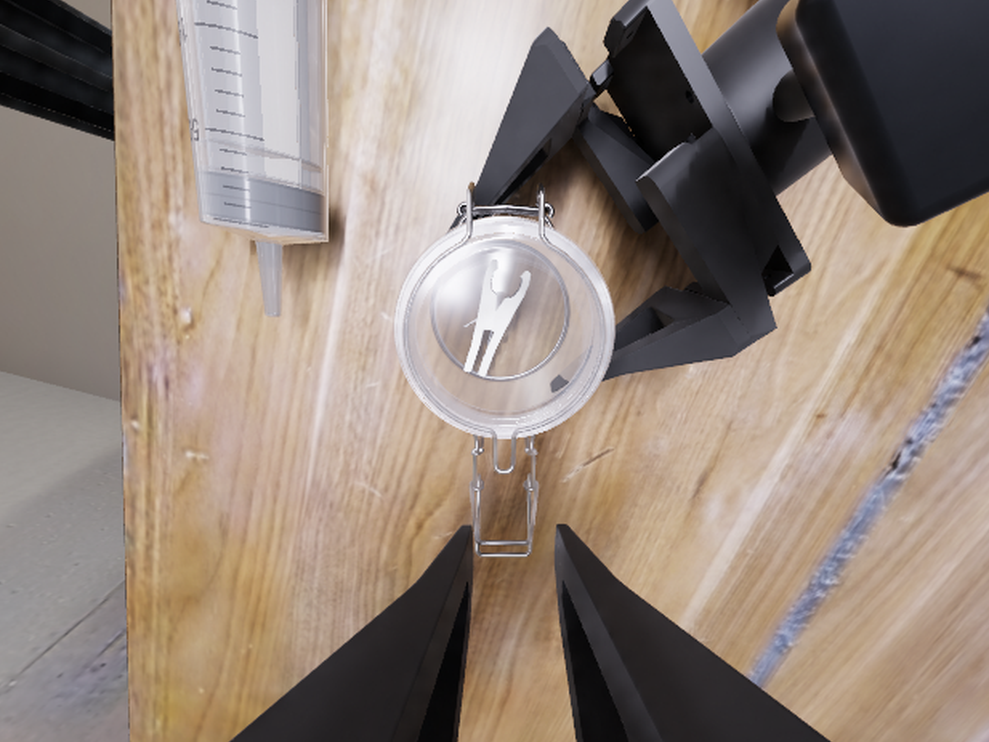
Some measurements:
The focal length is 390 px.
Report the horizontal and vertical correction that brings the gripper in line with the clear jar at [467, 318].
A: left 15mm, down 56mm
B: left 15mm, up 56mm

B

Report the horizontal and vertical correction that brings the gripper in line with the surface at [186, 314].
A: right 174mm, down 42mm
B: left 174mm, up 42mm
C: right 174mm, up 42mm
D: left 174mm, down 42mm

B

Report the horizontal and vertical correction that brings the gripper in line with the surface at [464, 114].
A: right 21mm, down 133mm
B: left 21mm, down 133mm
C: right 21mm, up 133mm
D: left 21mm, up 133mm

D

